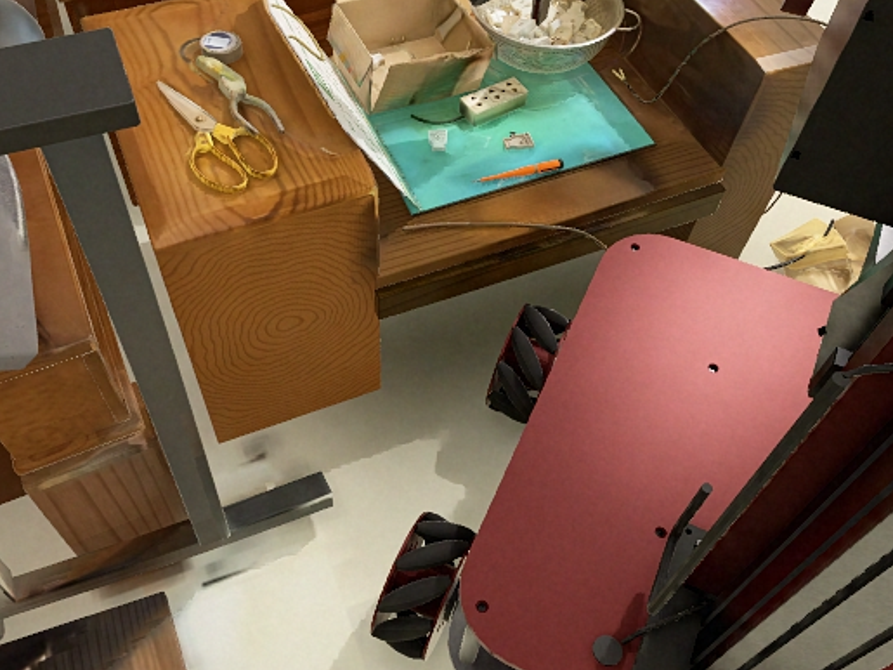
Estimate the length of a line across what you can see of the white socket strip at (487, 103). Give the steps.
Real span ≈ 10.8 cm
Endpoints: (462, 114), (526, 88)
Apparent span = sqrt((526 - 462)^2 + (114 - 88)^2) = 69 px
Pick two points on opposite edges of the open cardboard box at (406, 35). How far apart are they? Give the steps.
Real span ≈ 22.7 cm
Endpoints: (333, 49), (478, 23)
Apparent span = sqrt((478 - 333)^2 + (49 - 23)^2) = 147 px
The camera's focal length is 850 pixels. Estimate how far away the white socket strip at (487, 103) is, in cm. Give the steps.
Depth = focal length * real span / apparent span = 850 * 10.8 / 69 = 133.0 cm
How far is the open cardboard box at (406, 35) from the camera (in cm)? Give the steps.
Depth = focal length * real span / apparent span = 850 * 22.7 / 147 = 131.3 cm
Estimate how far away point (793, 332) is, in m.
1.04
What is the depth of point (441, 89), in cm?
131.5
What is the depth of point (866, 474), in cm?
52.5
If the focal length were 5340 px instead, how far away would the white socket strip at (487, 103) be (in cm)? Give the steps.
Depth = focal length * real span / apparent span = 5340 * 10.8 / 69 = 835.8 cm
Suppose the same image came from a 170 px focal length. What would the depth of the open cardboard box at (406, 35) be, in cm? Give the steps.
Depth = focal length * real span / apparent span = 170 * 22.7 / 147 = 26.3 cm
